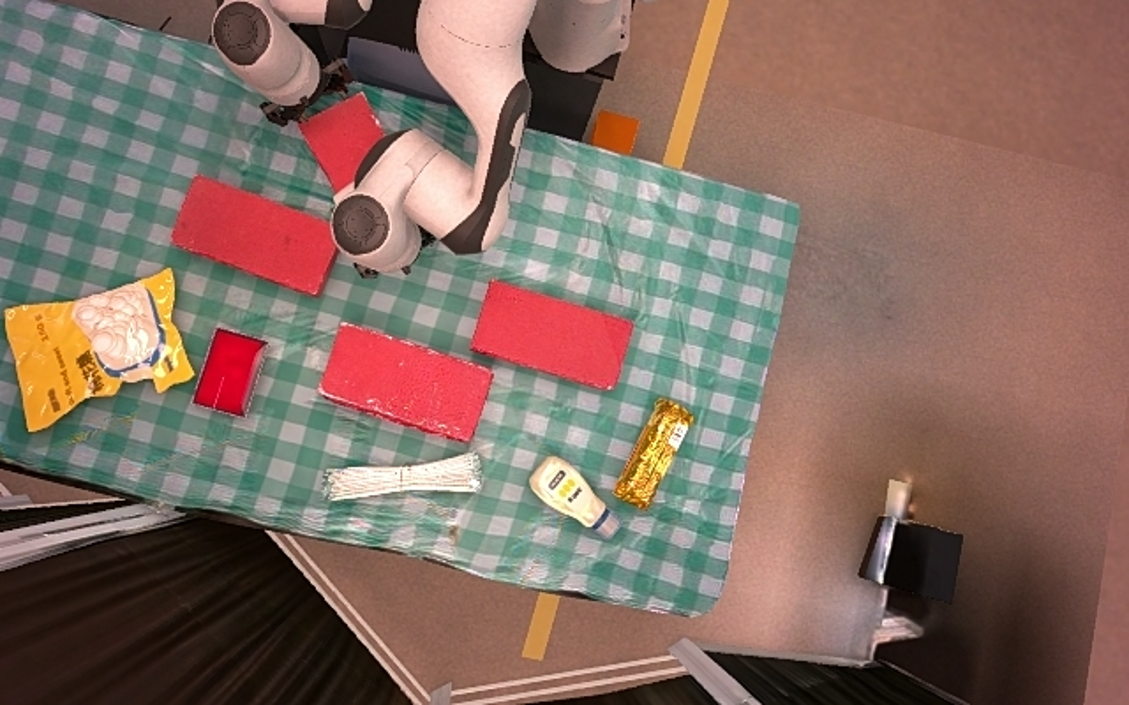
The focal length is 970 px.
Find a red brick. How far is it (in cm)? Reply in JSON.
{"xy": [514, 323], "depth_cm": 149.7}
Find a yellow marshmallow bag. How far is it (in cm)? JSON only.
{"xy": [92, 332], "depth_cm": 143.5}
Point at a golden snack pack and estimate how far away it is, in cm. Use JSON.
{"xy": [660, 455], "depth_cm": 149.9}
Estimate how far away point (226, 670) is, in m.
1.231
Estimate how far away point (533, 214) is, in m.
1.563
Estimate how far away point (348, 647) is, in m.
1.833
